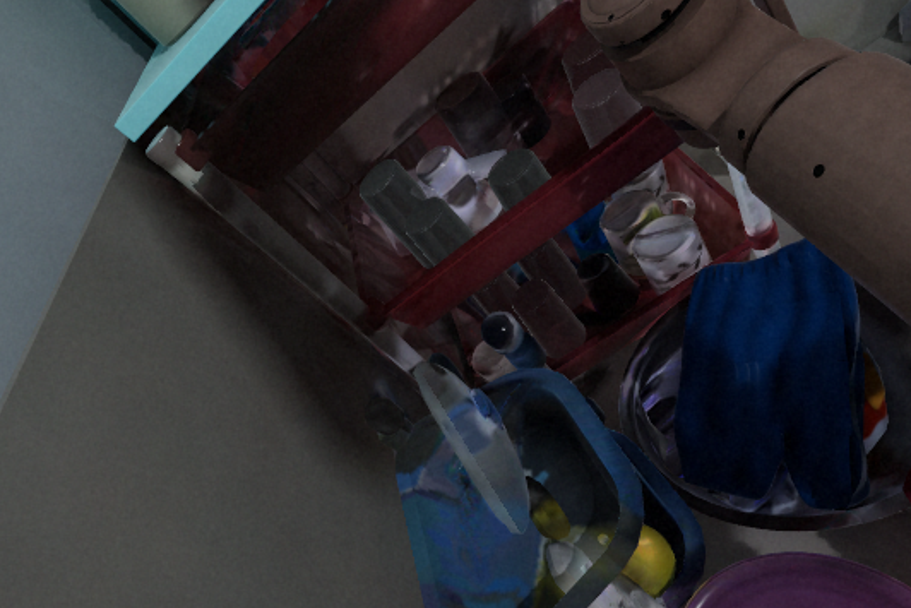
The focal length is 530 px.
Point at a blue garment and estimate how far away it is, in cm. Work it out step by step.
Position in the image: (740, 379)
Endpoints: (763, 257), (772, 481)
Size in pixels = √((772 − 763)² + (481 − 257)²) = 224 px
Physical size ≈ 23.0 cm
Depth = focal length × physical size / size in pixels = 530 × 23.0 / 224 = 54.4 cm
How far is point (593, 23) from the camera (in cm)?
30.3
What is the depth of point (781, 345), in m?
0.512
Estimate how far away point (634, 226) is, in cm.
66.9
